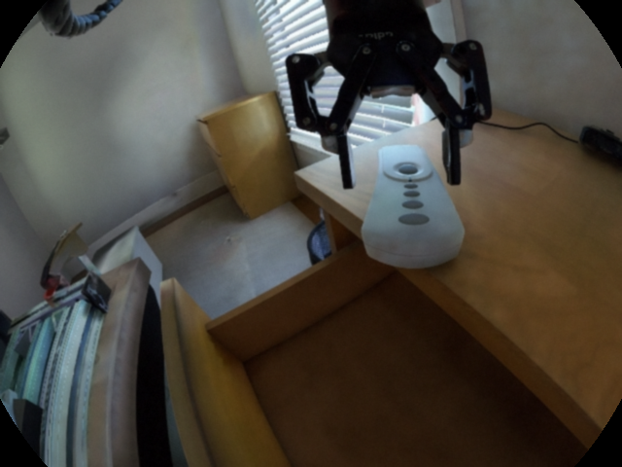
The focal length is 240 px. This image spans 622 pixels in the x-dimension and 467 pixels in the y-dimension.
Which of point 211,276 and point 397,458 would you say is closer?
point 397,458

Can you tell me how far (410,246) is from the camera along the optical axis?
4.65 inches

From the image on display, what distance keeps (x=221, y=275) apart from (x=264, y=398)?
110.0cm

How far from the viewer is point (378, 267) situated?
0.368m

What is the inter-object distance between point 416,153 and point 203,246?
62.90 inches

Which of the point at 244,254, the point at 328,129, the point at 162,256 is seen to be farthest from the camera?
the point at 162,256

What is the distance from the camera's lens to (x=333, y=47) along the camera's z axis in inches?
5.18

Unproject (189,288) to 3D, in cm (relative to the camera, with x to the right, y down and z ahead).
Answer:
(-70.7, 31.8, 126.0)

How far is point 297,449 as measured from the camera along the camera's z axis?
8.48 inches

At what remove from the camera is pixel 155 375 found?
0.684ft

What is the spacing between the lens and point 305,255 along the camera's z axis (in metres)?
1.267

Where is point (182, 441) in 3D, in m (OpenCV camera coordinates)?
(-0.091, 0.146, 0.109)

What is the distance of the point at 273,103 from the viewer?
1333mm

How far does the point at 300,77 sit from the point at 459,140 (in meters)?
0.114

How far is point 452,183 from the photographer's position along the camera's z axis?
14.0cm

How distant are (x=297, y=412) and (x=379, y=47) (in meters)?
0.386

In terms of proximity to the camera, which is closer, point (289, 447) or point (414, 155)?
point (414, 155)
